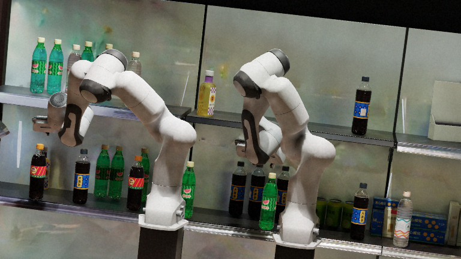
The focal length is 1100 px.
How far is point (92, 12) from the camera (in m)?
4.83
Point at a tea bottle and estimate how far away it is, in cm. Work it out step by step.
Position in the image: (207, 90)
Opposite edges: (204, 116), (209, 70)
Apparent size = sqrt((209 - 204)^2 + (116 - 70)^2) = 46 px
Physical size ≈ 19.1 cm
Depth = focal length * physical size / apparent size = 1100 * 19.1 / 46 = 456.7 cm
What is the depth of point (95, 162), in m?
4.91
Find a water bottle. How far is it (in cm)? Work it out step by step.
Position in the image: (406, 205)
Opposite edges: (399, 247), (407, 190)
Apparent size = sqrt((407 - 399)^2 + (247 - 190)^2) = 58 px
Physical size ≈ 23.5 cm
Depth = focal length * physical size / apparent size = 1100 * 23.5 / 58 = 445.7 cm
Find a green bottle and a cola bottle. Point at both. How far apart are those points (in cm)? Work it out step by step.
Green bottle: pixel (268, 208), depth ≈ 455.7 cm
Cola bottle: pixel (135, 185), depth ≈ 463.2 cm
Offset in the image plane ≈ 56.2 cm
Depth offset = 463.2 - 455.7 = 7.5 cm
Distance = sqrt(offset in the image plane^2 + depth offset^2) = sqrt(56.2^2 + 7.5^2) = 56.7 cm
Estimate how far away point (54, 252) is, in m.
4.99
